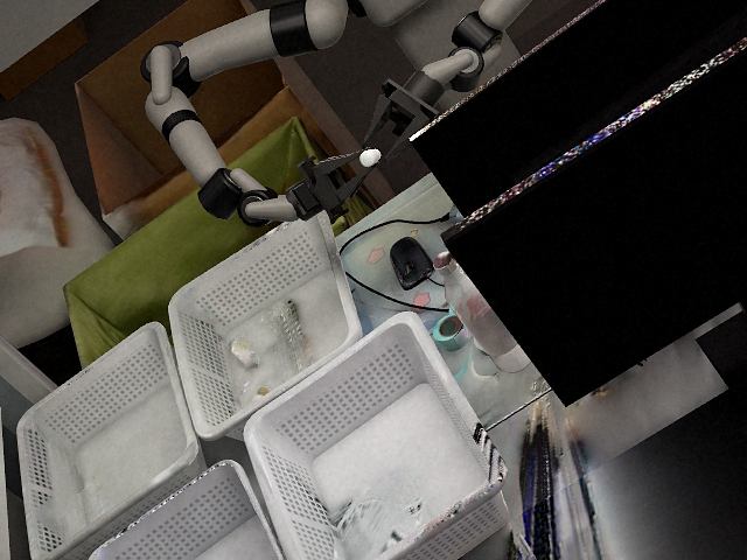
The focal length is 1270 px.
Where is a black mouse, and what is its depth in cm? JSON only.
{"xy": [404, 263], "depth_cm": 207.0}
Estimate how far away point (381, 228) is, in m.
2.21
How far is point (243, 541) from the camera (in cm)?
188.9
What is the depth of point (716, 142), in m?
1.42
